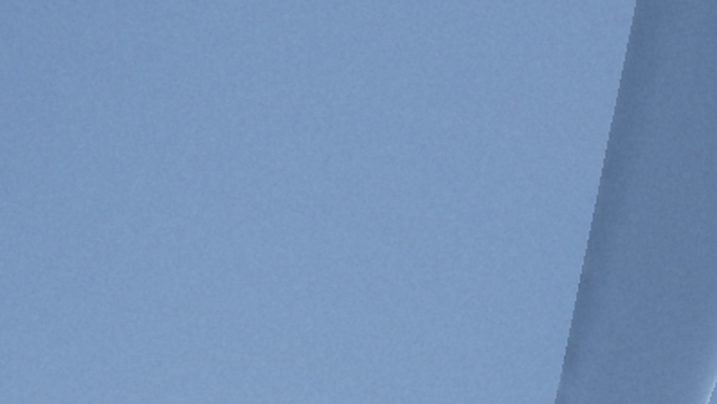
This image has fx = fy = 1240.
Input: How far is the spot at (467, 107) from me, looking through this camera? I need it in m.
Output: Around 0.086 m
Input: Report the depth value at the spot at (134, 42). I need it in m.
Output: Around 0.069 m
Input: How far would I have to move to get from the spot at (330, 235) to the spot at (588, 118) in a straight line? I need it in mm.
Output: Around 21 mm
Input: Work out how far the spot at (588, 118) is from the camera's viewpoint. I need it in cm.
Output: Around 8.7 cm
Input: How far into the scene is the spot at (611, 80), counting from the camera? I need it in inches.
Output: Around 3.3 in
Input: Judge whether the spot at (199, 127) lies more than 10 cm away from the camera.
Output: No
